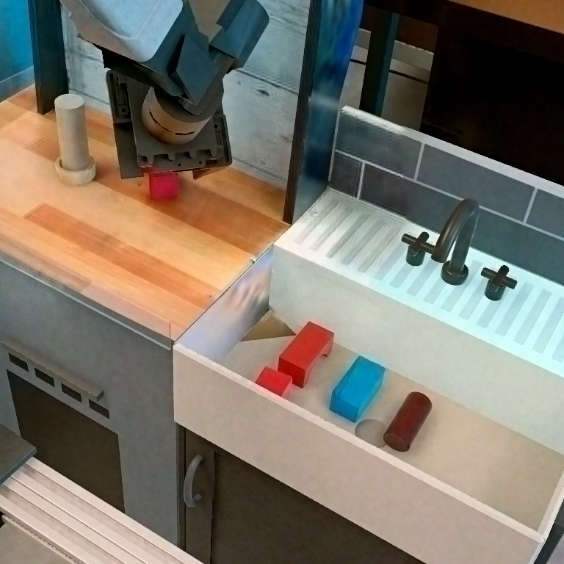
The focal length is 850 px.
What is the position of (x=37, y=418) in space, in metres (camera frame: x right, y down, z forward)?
(-0.292, 0.163, 1.014)

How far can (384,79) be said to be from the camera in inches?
70.35

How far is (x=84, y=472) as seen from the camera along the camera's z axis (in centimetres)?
103.0

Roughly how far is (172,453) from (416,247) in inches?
13.09

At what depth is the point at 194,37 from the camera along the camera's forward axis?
626mm

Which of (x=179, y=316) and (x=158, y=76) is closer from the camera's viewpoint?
(x=158, y=76)

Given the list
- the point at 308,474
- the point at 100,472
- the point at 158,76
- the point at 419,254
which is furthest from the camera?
the point at 100,472

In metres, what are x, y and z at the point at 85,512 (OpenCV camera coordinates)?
(-0.126, 0.148, 0.542)

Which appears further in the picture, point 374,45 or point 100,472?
point 374,45

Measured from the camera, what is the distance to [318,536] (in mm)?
826

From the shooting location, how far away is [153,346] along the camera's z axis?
2.595 ft

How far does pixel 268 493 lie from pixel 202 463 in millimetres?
77

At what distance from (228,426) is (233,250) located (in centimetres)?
17.6

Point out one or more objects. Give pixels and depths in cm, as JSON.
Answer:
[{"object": "ring", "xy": [72, 180], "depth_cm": 88.5}, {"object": "dark red cylinder", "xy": [411, 407], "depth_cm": 78.8}, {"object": "blue block", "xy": [350, 390], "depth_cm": 79.5}, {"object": "red rectangular block", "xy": [310, 344], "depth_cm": 83.4}, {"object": "pale cylinder", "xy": [78, 149], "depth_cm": 86.8}]

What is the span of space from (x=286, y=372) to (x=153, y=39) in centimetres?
36.6

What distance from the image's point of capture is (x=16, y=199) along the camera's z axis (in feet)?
2.84

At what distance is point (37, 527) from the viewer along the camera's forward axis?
0.53 meters

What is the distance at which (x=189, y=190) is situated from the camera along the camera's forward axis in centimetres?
89.9
